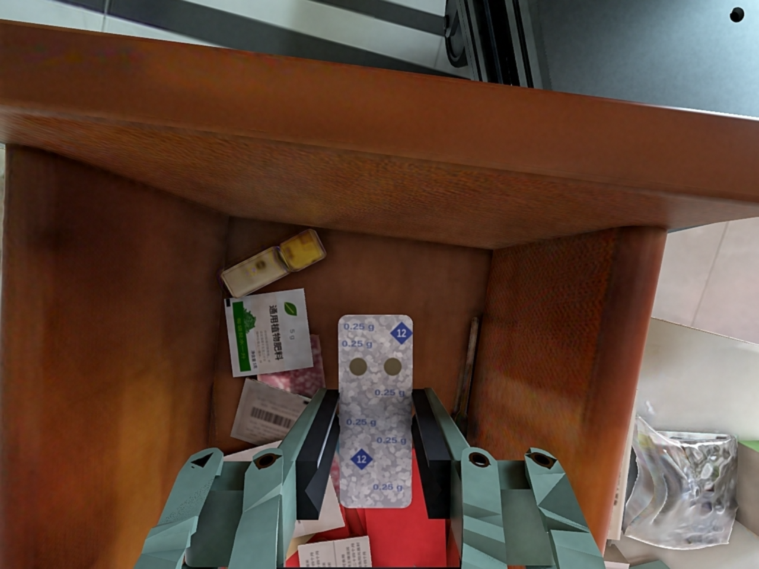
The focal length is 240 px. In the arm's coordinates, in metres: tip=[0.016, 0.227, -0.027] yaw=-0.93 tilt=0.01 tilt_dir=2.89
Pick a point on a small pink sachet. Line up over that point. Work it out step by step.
Small pink sachet: at (306, 379)
Going straight down, the gripper lands at: (377, 364)
Error right in the picture ≈ -0.056 m
Error up in the picture ≈ -0.010 m
Picture right, in the arm's axes = (cos(yaw), sin(yaw)) = (cos(-0.93), sin(-0.93)) = (0.598, -0.802)
Picture up, in the arm's axes = (-sin(yaw), cos(yaw)) = (0.802, 0.598)
Move = error right × picture right + error up × picture up = -0.056 × (0.598, -0.802) + (-0.010) × (0.802, 0.598) = (-0.042, 0.039) m
Target = tip + move = (0.016, 0.227) + (-0.042, 0.039) = (-0.026, 0.266) m
Length of the move = √((-0.042)² + 0.039²) = 0.057 m
Lined up before moving (within 0.02 m)? 0.057 ≥ 0.02, so no
